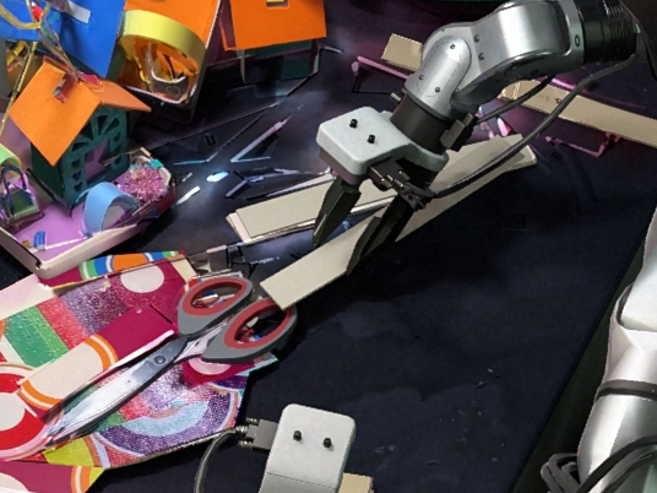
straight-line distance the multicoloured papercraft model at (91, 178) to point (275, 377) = 0.22 m
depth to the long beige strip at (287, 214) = 2.14 m
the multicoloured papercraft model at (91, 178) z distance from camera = 2.11 m
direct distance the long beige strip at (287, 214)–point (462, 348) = 0.19 m
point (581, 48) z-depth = 1.98 m
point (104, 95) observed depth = 2.09 m
